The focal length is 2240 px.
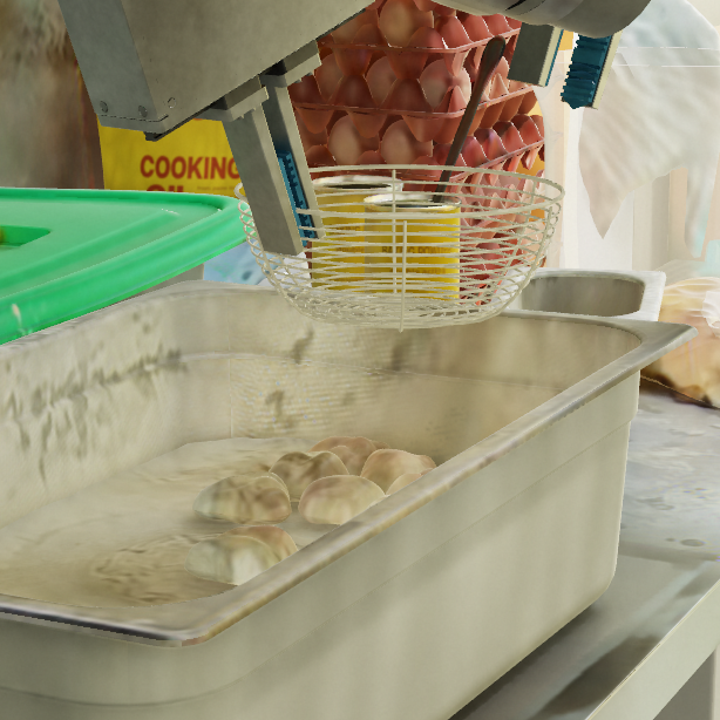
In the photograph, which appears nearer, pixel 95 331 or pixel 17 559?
pixel 17 559

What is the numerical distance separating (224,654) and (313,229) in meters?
0.30

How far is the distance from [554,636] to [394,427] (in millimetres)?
182

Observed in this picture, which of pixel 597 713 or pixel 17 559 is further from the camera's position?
pixel 17 559

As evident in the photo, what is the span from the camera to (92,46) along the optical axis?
3.186ft

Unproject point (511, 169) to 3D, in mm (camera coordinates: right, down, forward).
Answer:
(129, -162, 1911)

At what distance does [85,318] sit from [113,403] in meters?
0.05

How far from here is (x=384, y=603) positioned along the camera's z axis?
0.93m

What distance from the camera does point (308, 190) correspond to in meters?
1.05

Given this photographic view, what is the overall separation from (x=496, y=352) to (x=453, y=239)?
0.39m

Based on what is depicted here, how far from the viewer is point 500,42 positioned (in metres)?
1.70

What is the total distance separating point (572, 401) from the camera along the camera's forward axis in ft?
3.44

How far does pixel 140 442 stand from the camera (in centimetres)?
127.9

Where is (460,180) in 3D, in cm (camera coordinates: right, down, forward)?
(8.0, -14.5, 180.3)

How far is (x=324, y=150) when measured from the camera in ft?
5.93

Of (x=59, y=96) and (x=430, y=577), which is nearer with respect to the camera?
(x=430, y=577)

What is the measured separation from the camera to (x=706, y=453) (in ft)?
4.89
